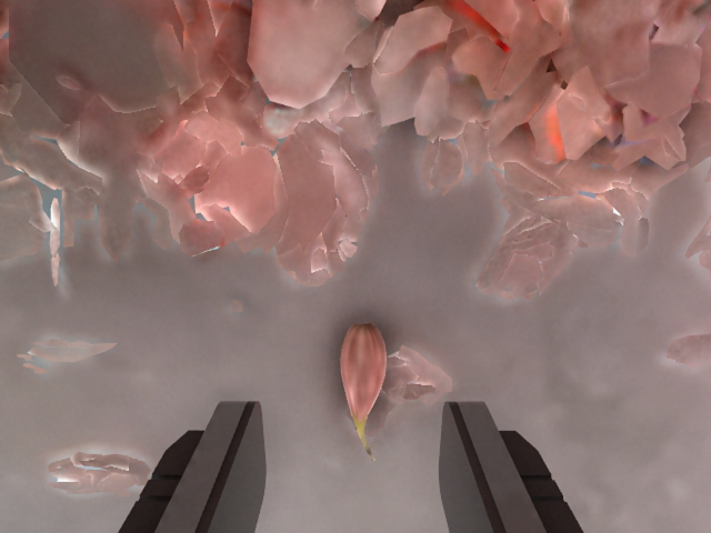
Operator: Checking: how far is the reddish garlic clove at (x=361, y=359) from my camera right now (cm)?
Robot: 11.1 cm
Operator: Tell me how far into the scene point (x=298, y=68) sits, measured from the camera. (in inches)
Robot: 3.7 in
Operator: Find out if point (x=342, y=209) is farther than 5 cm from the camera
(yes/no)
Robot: yes
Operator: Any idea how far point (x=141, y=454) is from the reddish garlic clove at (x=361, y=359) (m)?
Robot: 0.075 m
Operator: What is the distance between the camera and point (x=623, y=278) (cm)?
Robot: 11.6 cm
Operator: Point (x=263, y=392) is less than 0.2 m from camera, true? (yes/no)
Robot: yes
